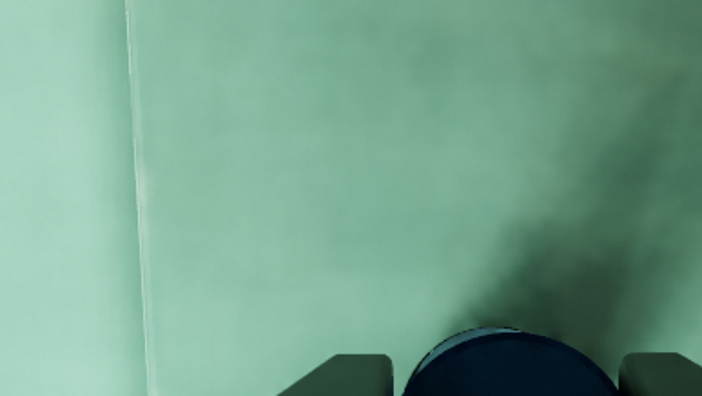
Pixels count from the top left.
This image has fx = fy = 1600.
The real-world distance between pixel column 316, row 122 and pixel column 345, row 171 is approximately 0.2 inches.
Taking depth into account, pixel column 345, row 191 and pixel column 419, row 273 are 0.4 inches apart.
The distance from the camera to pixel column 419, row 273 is 5.6 inches.
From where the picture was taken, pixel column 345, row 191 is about 5.6 inches away.
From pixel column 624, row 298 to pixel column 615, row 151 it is 0.5 inches.
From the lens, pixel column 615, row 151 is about 5.6 inches away.
